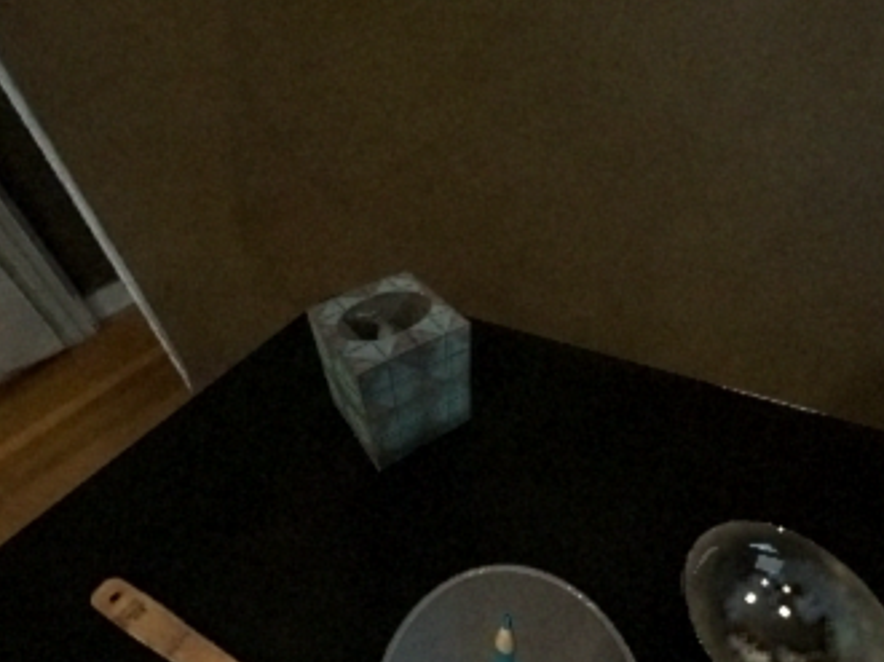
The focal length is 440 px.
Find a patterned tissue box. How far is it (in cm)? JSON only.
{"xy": [365, 373], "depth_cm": 34.6}
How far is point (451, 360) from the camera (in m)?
0.400
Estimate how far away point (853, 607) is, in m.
0.291
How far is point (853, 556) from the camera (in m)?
0.358
